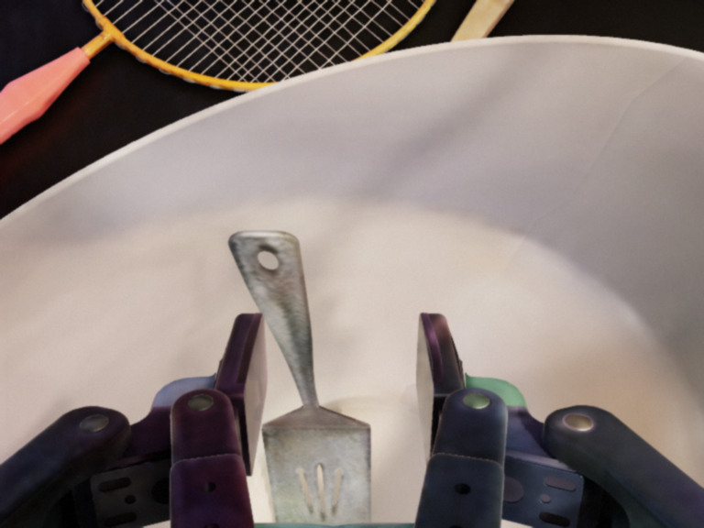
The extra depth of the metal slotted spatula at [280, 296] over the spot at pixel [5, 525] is 137 millimetres.
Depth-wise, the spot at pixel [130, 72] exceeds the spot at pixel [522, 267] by 267 millimetres.
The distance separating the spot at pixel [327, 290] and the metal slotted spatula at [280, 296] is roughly 45 millimetres.
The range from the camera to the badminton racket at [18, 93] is 496 millimetres.
